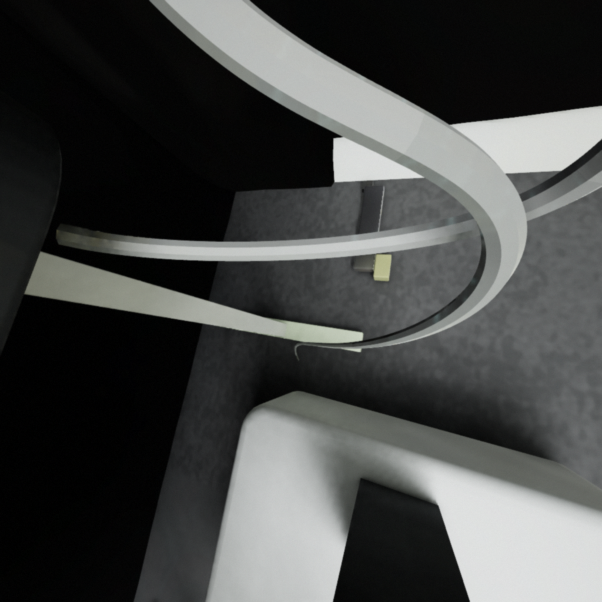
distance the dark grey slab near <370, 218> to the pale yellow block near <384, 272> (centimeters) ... 22.4
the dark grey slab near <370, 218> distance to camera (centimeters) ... 92.0
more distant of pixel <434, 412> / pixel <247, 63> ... pixel <434, 412>
